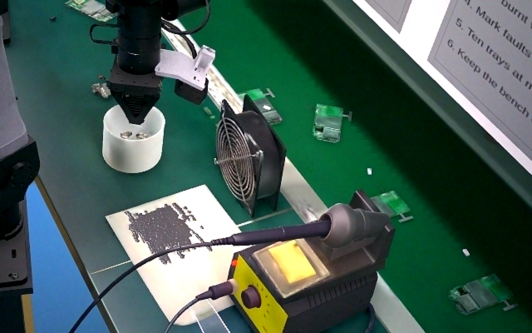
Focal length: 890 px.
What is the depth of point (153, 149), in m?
1.266
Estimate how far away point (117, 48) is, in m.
1.164
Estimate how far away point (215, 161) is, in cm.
131.9
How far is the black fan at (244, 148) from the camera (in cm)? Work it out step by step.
Physical span ≈ 14.4 cm
Edges: (220, 112), (278, 198)
Apparent span = √((278 − 220)² + (198 − 112)²) = 104 px
Distance = focal length × physical span / apparent span = 890 × 14.4 / 104 = 123.2 cm
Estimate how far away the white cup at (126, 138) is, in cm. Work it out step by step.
Physical span ≈ 8.4 cm
Edges: (103, 138), (162, 140)
Apparent span = √((162 − 103)² + (140 − 138)²) = 59 px
Distance = focal length × physical span / apparent span = 890 × 8.4 / 59 = 126.7 cm
